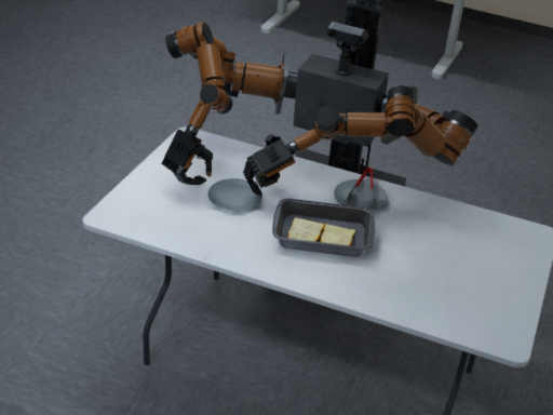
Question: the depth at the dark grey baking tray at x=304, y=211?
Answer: Roughly 10.4ft

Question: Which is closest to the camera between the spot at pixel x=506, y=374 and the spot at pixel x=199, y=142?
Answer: The spot at pixel x=199, y=142

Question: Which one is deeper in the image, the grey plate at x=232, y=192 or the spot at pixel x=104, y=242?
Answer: The spot at pixel x=104, y=242

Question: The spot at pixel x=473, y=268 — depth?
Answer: Roughly 9.9ft

